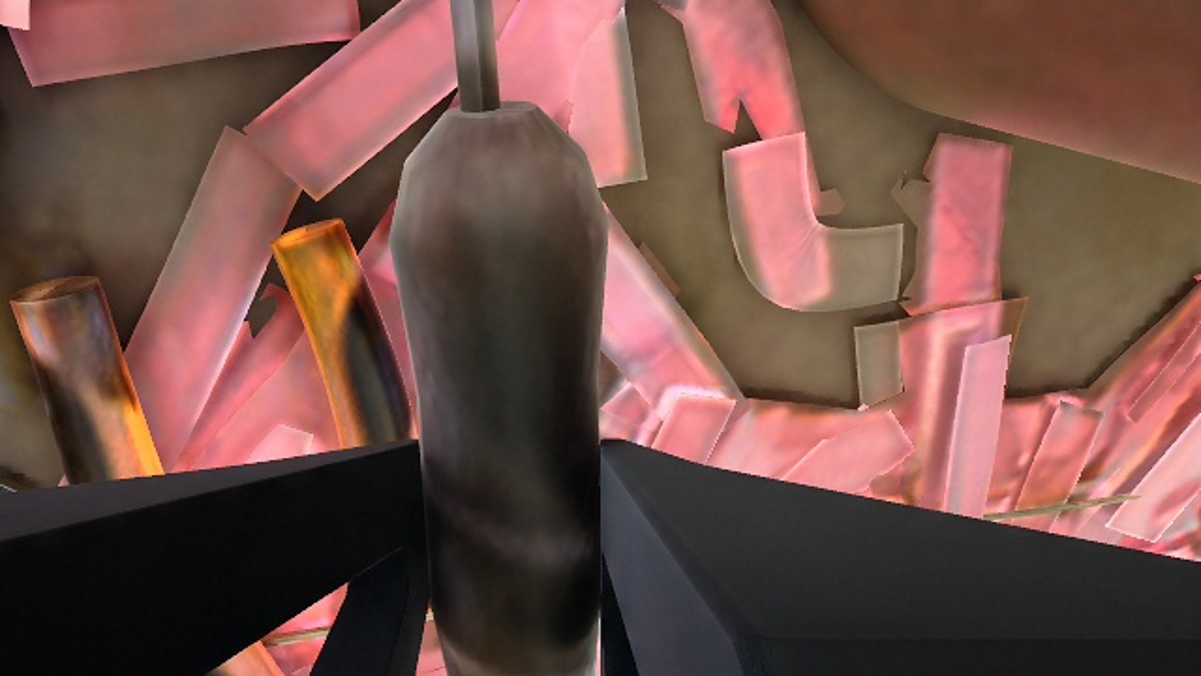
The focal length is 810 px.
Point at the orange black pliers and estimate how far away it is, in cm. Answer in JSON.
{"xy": [83, 397], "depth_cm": 13.2}
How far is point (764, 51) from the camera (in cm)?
14.9
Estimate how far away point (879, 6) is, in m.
0.121
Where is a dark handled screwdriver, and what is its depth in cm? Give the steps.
Location: (528, 571)
Edge pixels: (407, 338), (600, 338)
Span in the image = 600 - 407 = 193 px
Physical span ~ 1.8 cm
Distance = focal length * physical span / span in the image = 810 * 1.8 / 193 = 7.6 cm
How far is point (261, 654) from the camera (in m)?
0.165
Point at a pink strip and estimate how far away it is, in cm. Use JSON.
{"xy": [961, 280], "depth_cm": 17.9}
